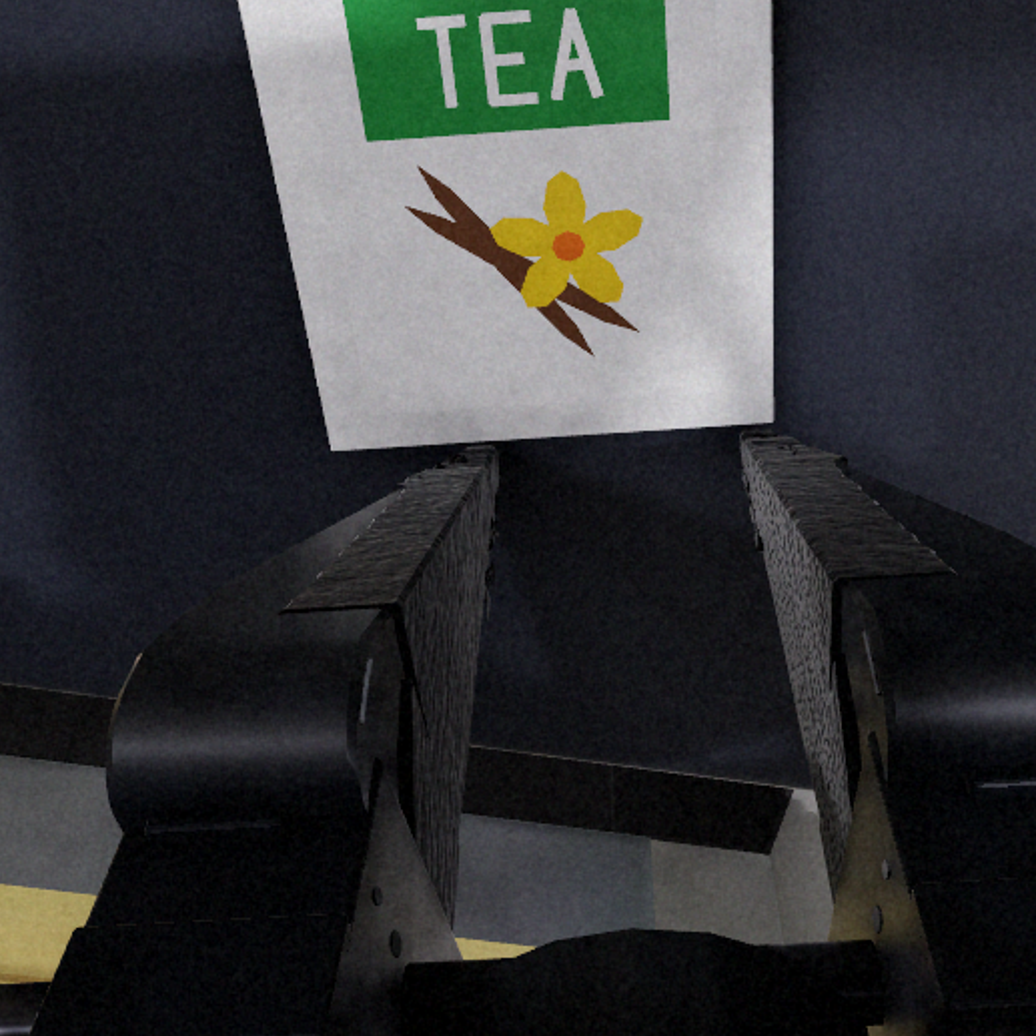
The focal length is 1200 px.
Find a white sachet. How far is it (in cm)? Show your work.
Position in the image: (532, 259)
Opposite edges: (274, 180), (773, 142)
Apparent span = √((773 - 274)² + (180 - 142)²) = 500 px
Real span ≈ 6.4 cm
Depth = focal length × real span / apparent span = 1200 × 6.4 / 500 = 15.4 cm
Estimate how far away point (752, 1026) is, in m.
0.076
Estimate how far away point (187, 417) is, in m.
0.176
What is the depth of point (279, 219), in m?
0.162
